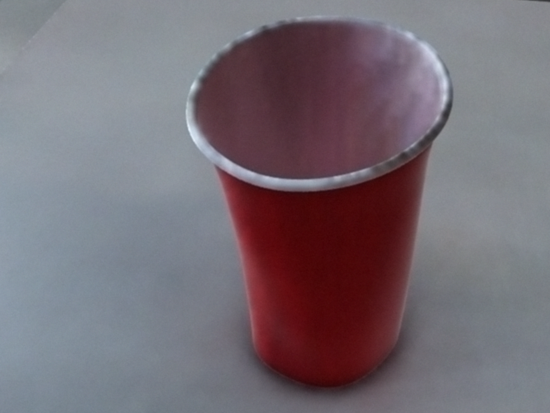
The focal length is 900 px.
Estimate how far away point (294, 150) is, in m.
0.370
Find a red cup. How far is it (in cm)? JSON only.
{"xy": [338, 231], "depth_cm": 30.1}
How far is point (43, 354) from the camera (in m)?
0.382
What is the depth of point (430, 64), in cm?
32.0
